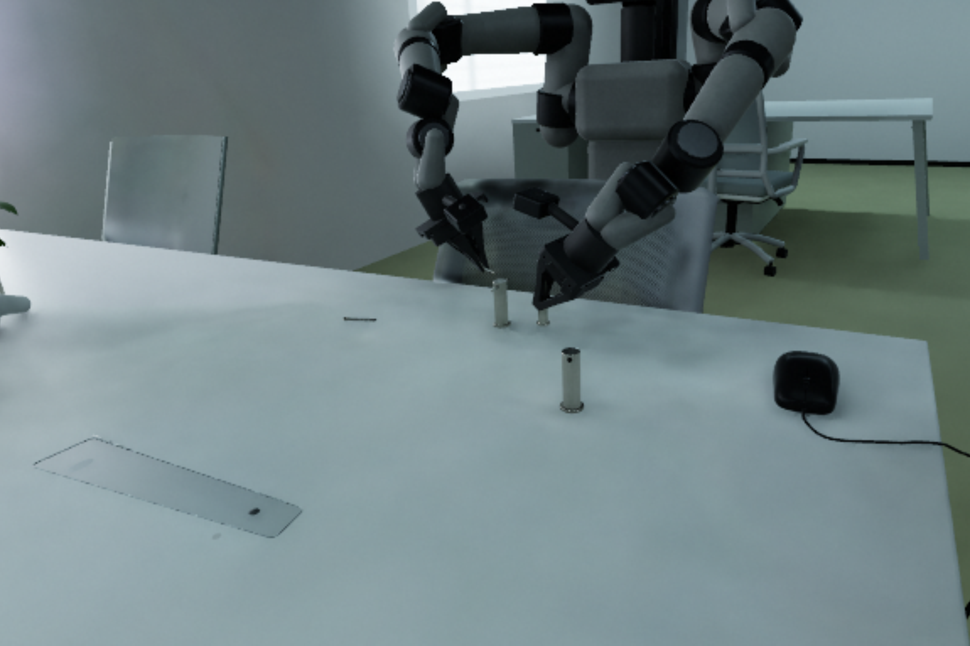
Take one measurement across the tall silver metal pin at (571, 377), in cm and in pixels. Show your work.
Real size ≈ 6.8 cm
Edge pixels: (571, 347), (571, 412)
Size in pixels = 412 − 347 = 65 px
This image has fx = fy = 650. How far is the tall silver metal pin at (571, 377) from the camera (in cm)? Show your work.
Distance = focal length × real size / size in pixels = 650 × 6.8 / 65 = 68.0 cm
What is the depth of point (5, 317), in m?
1.052
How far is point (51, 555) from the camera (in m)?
0.505
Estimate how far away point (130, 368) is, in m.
0.834
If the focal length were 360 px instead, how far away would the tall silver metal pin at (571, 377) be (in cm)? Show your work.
Distance = focal length × real size / size in pixels = 360 × 6.8 / 65 = 37.7 cm
